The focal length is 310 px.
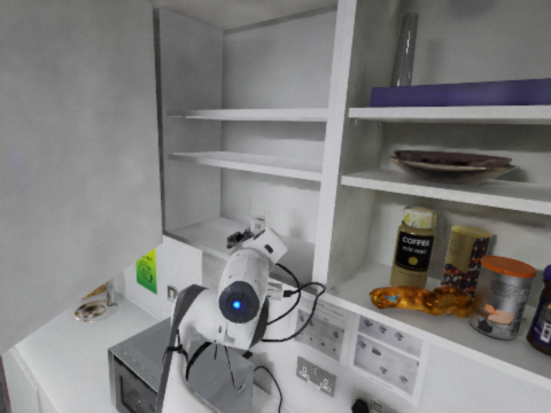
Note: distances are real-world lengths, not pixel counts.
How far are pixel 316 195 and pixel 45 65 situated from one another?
73.8 cm

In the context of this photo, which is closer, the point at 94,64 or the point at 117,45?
the point at 94,64

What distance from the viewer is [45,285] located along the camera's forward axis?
56.9 centimetres

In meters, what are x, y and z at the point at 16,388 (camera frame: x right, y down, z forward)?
(-1.300, 0.914, 1.452)

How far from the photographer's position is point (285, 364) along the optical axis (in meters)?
1.170

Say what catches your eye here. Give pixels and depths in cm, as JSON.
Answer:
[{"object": "double wall socket", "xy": [315, 374], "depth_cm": 109.5}, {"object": "cupboard door", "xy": [6, 168], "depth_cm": 47.6}, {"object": "purple flat box", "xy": [512, 92], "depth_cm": 50.0}, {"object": "plate", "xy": [456, 176], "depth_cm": 59.1}]

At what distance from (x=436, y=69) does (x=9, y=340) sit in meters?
1.021

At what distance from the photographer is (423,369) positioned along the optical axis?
0.883 m

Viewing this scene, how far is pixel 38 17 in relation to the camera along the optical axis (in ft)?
1.685

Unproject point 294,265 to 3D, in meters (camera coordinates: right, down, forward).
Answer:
(0.047, 0.157, 0.839)

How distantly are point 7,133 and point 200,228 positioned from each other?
66.2cm

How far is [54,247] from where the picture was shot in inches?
23.02

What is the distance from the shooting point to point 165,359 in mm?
487

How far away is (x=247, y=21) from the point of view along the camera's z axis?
0.988m

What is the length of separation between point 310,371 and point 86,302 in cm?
139.1

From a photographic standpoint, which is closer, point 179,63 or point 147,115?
point 147,115

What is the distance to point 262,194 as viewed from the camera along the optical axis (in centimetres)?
110.2

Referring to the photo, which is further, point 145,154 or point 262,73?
point 262,73
